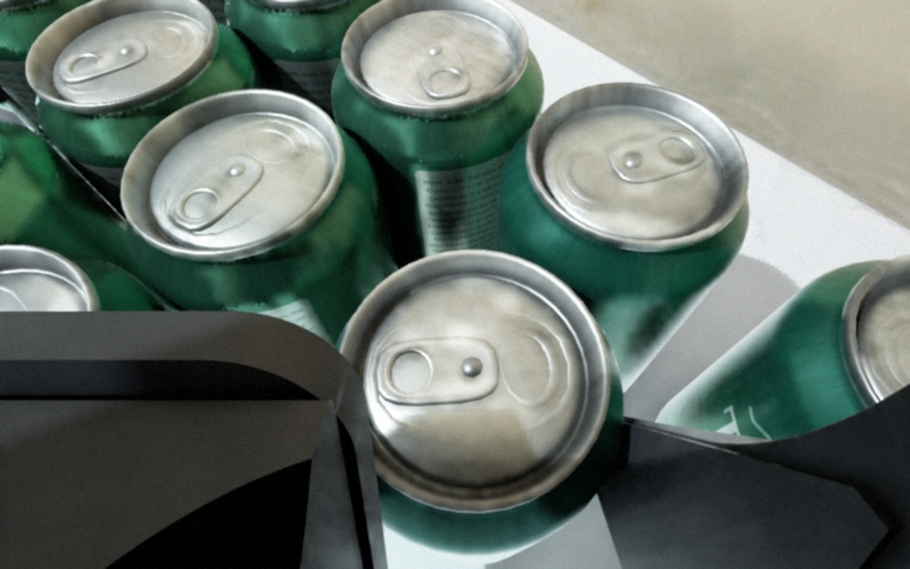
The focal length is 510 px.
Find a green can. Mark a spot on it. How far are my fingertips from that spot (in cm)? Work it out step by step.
Where the fingertips would meet: pixel (447, 425), depth ≈ 13.9 cm
Green can: pixel (514, 452), depth ≈ 9.6 cm
Ahead = object depth − fingertip depth = 9.6 − 13.9 = -4.3 cm
Right of the fingertips ≈ 1.3 cm
Down from the fingertips ≈ -0.7 cm
Distance = √(ahead² + right² + down²) = √((-4.3)² + 1.3² + (-0.7)²) = 4.5 cm
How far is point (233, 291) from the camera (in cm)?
11.9
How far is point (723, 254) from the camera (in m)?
0.123
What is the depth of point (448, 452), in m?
0.096
